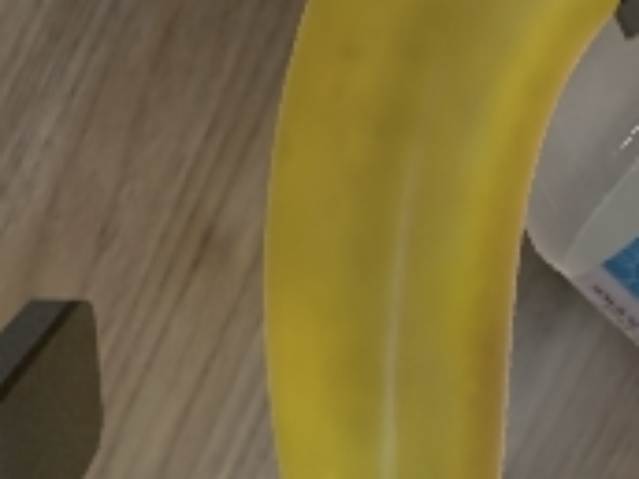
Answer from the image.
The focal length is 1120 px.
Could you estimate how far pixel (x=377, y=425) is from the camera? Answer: 150 millimetres
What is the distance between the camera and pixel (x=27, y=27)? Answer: 284 millimetres
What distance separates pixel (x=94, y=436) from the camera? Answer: 151 millimetres
